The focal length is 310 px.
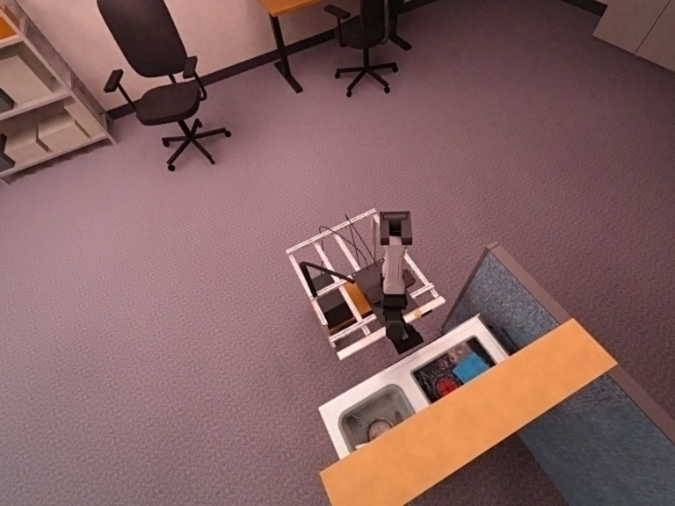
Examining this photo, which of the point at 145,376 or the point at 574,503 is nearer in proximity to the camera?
the point at 574,503

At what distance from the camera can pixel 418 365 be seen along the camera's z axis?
3.584ft

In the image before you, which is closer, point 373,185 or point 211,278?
point 211,278

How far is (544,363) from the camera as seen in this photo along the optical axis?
66.1 centimetres

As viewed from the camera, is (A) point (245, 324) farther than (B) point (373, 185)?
No

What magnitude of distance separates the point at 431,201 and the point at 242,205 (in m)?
1.443

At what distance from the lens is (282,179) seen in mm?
2547

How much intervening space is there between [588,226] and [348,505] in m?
2.266

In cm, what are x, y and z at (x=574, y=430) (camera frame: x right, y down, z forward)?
(80.6, 60.2, 105.8)

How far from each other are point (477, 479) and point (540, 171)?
6.725ft

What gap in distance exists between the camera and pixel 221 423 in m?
1.646

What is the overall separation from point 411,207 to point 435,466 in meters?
1.857

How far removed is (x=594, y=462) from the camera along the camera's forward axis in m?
1.037

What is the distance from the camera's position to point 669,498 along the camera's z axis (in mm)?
815

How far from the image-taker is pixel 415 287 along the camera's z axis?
1.932 metres

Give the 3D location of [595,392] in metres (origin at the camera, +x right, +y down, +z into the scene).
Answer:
(0.735, 0.397, 0.887)

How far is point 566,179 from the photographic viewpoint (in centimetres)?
224.2
